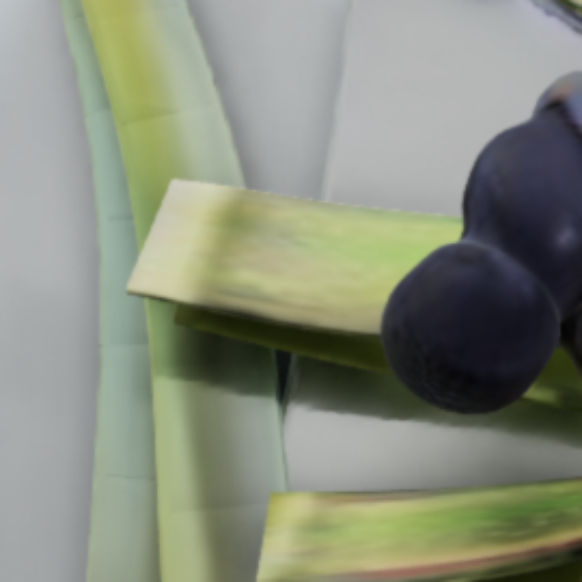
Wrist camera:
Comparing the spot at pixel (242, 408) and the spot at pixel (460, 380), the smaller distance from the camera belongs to the spot at pixel (460, 380).
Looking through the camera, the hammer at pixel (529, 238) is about 9.5 cm away.
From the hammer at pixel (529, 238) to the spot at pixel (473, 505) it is 8.4 cm.
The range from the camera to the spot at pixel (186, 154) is 18.7 cm.
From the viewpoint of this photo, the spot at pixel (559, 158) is 9.7 cm away.
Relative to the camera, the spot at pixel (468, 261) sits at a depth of 9.2 cm.
